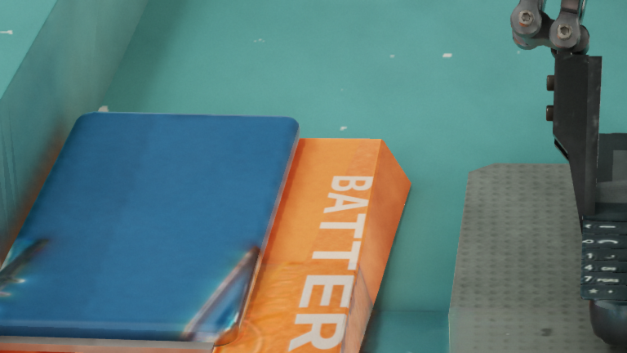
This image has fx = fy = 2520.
Compute the depth of the blue rectangular slab located at (173, 265) in camera coordinates.
=> 78.0 cm.
How far is the spot at (168, 78) away from the blue rectangular slab located at (173, 265)?
=> 21.7 cm.
What distance is there between the spot at (144, 27) and the spot at (423, 237)?
=> 23.1 cm.
Out of the spot at (553, 70) and the spot at (423, 237), which is closer in?
=> The spot at (423, 237).
If I'm looking through this camera, how far away is the spot at (503, 339)?
=> 78.1 cm.
